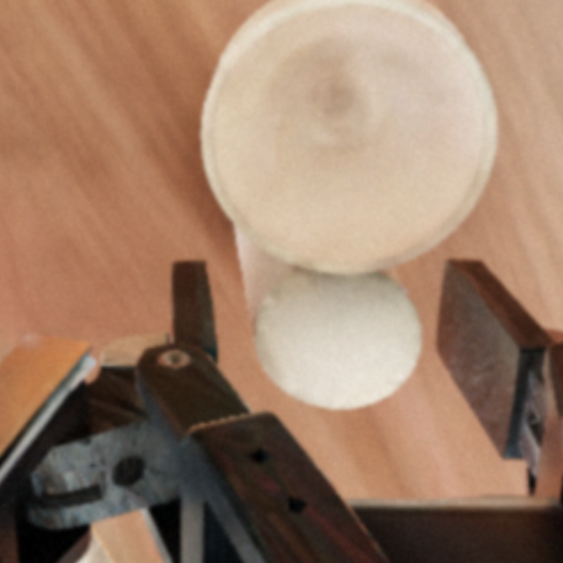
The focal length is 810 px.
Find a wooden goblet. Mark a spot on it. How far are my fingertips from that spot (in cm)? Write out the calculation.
Where the fingertips would meet: pixel (319, 297), depth: about 17.0 cm
Wooden goblet: pixel (312, 99), depth: about 15.6 cm
Forward = object depth - fingertip depth = 15.6 - 17.0 = -1.4 cm
Right of the fingertips: about -0.4 cm
Down from the fingertips: about -4.0 cm
Distance = sqrt(forward^2 + right^2 + down^2) = sqrt((-1.4)^2 + (-0.4)^2 + (-4.0)^2) = 4.3 cm
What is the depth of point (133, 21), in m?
0.202
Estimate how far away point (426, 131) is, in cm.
14.4
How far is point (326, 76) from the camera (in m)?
0.154
